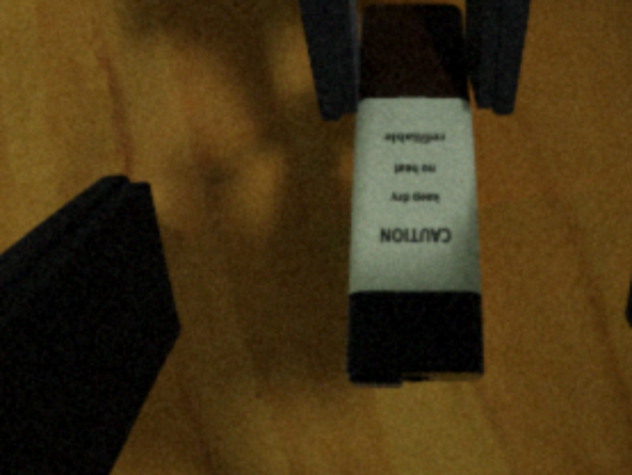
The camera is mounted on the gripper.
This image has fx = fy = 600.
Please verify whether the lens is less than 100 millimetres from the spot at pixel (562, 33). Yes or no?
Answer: No
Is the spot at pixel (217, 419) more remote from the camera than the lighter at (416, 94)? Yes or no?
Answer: Yes
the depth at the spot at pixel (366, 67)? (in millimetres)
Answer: Approximately 122 millimetres
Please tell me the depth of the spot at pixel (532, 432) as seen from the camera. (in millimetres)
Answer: Approximately 226 millimetres
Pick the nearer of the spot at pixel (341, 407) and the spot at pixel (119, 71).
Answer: The spot at pixel (341, 407)
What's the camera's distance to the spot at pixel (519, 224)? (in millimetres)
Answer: Approximately 230 millimetres
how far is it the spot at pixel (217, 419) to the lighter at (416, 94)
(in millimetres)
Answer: Approximately 218 millimetres
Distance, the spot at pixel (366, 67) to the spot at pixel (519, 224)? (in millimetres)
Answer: Approximately 132 millimetres
